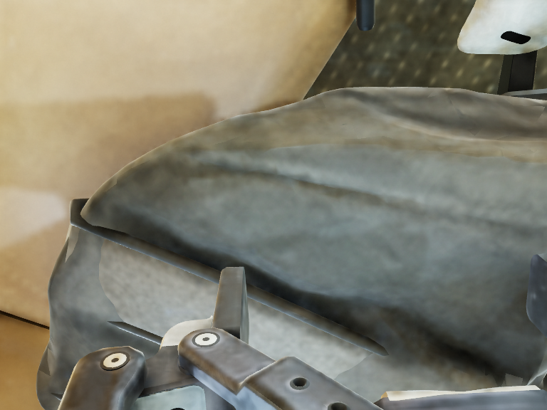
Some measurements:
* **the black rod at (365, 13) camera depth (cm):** 29.1
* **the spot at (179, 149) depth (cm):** 23.6
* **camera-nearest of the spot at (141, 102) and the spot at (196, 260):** spot at (196, 260)
